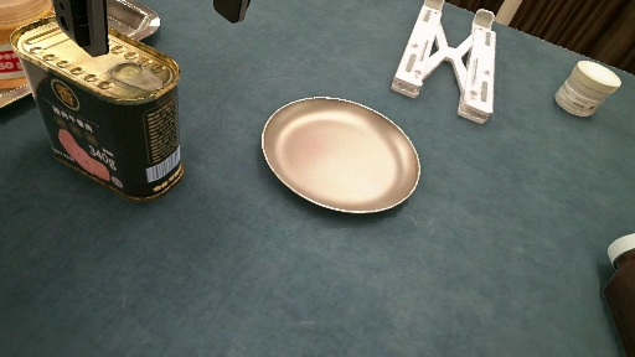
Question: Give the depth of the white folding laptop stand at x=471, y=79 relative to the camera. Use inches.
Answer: 18.5 inches

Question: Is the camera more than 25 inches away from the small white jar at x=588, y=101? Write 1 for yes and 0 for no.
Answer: 0

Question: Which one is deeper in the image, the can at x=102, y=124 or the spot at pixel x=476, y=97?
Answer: the spot at pixel x=476, y=97

